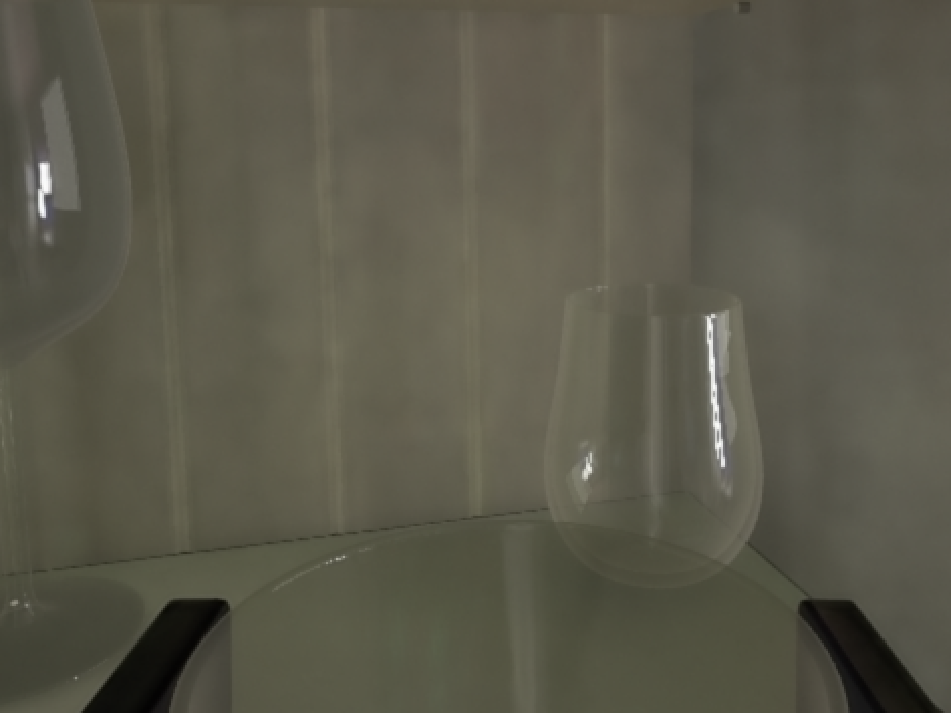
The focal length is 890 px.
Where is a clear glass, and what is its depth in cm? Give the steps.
Location: (609, 444)
Opposite edges: (552, 401), (759, 431)
Apparent span = √((759 − 552)² + (431 − 401)²) = 209 px
Real span ≈ 8.2 cm
Depth = focal length × real span ÷ apparent span = 890 × 8.2 ÷ 209 = 34.9 cm
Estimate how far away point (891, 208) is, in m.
0.292
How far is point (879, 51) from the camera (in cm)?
29.4
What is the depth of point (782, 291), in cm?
35.7
